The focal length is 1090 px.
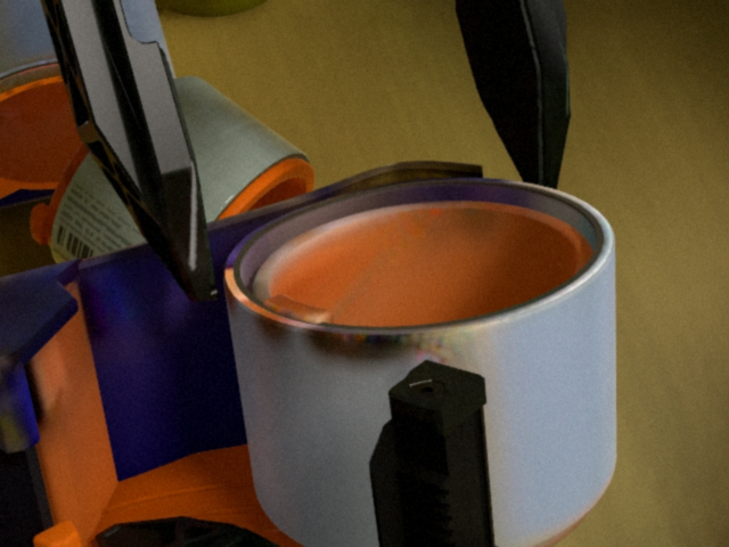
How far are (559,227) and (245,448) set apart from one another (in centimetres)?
9.2

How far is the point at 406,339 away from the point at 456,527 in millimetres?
36

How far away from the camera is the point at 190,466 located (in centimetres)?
25.8

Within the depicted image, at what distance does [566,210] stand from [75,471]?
0.12 meters

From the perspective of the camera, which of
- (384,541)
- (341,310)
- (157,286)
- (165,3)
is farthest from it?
(165,3)

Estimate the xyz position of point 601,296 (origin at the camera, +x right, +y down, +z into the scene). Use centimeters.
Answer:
(4.6, 0.5, 21.3)

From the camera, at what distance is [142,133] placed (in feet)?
0.70

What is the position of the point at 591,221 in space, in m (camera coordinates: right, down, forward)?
(0.049, -0.011, 0.234)

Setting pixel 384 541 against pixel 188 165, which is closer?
pixel 384 541

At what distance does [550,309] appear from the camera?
7.89 inches

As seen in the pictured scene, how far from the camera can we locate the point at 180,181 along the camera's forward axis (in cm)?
21.3

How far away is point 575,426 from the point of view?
0.21 meters

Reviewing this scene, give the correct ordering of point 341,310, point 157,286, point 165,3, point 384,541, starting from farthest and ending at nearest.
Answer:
point 165,3 > point 341,310 > point 157,286 > point 384,541

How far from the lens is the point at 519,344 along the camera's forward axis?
0.20 metres

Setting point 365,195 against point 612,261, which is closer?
point 612,261

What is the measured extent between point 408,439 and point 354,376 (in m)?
0.03

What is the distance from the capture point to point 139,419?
253mm

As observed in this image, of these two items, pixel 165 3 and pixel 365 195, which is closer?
pixel 365 195

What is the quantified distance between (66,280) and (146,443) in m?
0.05

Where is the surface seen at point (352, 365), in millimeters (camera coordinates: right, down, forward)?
(-2, 17, 198)

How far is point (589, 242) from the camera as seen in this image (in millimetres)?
238

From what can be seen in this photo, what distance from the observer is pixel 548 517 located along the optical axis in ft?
0.71

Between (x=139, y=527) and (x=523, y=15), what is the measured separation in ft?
0.46
